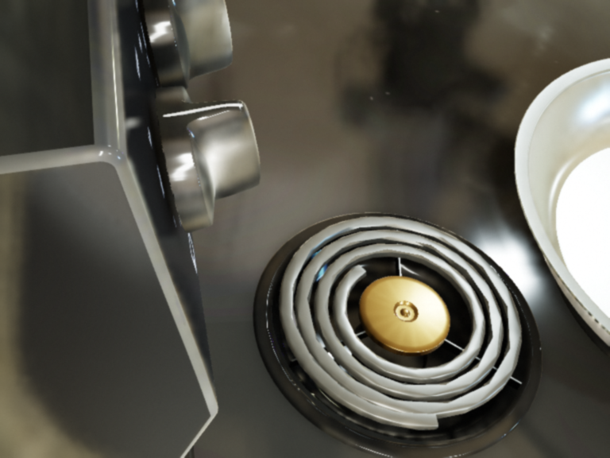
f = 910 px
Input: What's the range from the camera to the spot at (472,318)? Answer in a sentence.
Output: The distance between the lens and the spot at (472,318) is 55.2 cm.
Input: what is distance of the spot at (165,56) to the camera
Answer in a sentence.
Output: The camera is separated from the spot at (165,56) by 33.4 cm.
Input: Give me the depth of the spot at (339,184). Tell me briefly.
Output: The camera depth at the spot at (339,184) is 62.4 cm.
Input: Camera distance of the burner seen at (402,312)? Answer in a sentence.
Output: The camera's distance to the burner seen at (402,312) comes out to 54.4 cm.
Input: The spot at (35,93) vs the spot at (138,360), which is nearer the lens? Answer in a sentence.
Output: Checking the spot at (35,93) against the spot at (138,360), the one with less depth is the spot at (35,93).
